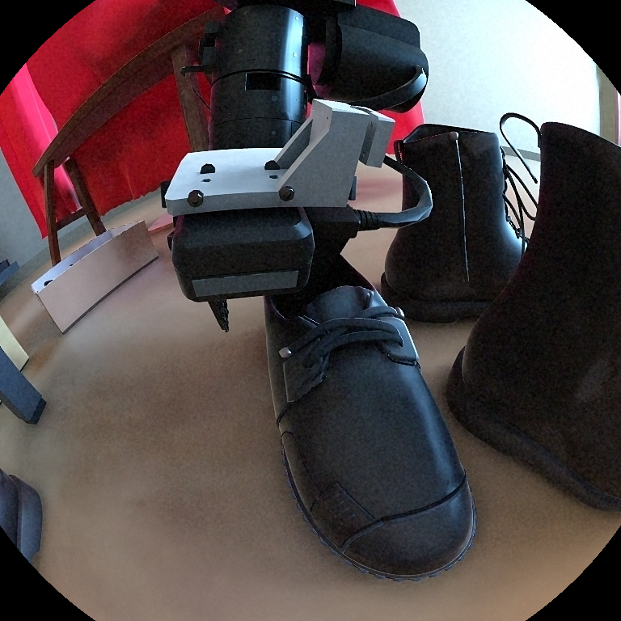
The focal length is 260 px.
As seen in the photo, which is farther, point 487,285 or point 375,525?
point 487,285

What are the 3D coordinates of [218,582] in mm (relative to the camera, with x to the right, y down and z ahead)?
(-54, 160, 85)

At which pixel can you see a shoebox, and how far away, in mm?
(103, 278), 411 mm

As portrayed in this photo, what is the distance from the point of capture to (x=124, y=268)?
0.45 meters

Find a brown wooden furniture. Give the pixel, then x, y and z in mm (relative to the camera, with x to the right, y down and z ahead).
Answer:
(113, 99), at (-456, -490, 332)

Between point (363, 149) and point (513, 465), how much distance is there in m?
0.20

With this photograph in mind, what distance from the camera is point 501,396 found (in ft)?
0.37

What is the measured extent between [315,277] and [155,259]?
0.53 m

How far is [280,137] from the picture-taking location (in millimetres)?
108

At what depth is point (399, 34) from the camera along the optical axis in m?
0.09

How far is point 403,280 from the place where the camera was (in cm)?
23.2

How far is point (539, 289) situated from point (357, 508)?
0.12m

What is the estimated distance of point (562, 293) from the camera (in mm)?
69

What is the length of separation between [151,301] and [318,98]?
37.8 cm

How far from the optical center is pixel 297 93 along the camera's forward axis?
102mm

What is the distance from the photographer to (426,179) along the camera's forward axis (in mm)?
181

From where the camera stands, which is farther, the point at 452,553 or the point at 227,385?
the point at 227,385

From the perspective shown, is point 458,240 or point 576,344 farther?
point 458,240

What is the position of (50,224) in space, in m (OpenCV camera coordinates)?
(-0.871, -0.289, 0.524)
